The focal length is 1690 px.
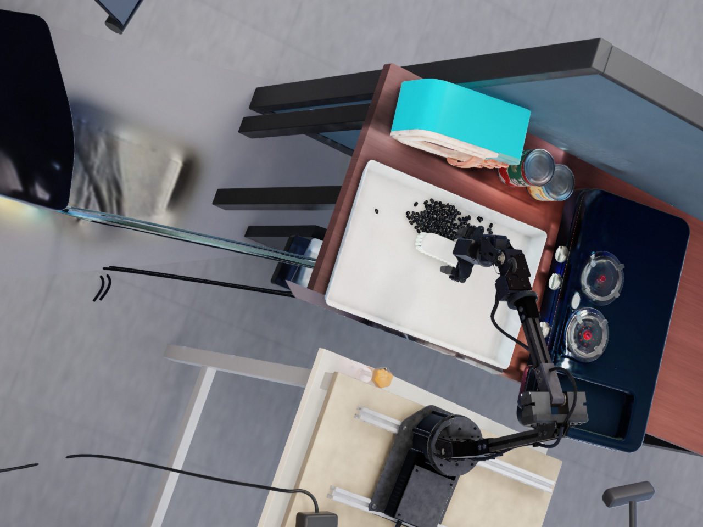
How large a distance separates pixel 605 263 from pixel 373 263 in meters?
0.441

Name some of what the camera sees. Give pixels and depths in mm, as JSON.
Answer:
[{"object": "white brush", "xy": [434, 244], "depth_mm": 2859}]

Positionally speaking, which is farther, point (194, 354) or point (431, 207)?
point (194, 354)

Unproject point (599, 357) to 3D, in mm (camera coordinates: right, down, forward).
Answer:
(439, 167, 2990)

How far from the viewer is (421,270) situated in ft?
9.448

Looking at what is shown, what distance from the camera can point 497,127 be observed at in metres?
2.796

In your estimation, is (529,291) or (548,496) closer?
(529,291)

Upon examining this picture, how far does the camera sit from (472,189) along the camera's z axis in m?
2.928

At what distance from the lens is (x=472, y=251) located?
2.735m

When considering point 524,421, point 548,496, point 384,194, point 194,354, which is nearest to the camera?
point 524,421

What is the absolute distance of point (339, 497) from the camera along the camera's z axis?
9.200 feet

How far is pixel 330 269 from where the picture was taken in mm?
2797

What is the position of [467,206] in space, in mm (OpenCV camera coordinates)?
(199, -98, 2904)

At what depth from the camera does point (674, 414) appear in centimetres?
315.9

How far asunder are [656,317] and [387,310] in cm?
53.0

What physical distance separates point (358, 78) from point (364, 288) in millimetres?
505

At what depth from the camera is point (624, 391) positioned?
3034 millimetres

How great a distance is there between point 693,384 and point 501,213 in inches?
21.36
